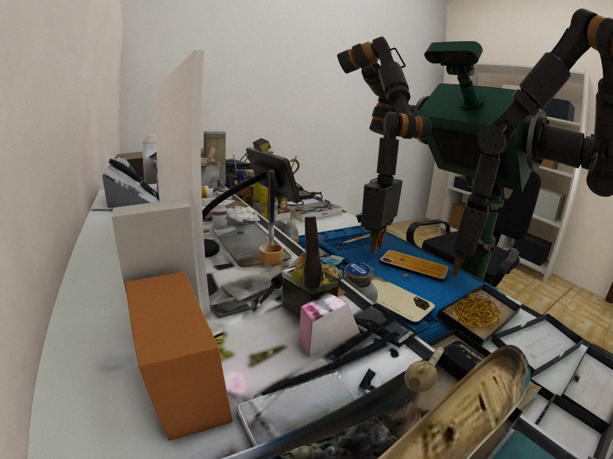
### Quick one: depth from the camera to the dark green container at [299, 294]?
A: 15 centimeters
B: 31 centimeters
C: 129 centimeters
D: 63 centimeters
B

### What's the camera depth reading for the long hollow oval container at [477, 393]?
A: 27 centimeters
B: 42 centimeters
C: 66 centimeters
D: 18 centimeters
D

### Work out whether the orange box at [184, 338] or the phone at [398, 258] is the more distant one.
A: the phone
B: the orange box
A

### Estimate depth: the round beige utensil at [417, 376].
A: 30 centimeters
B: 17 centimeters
B

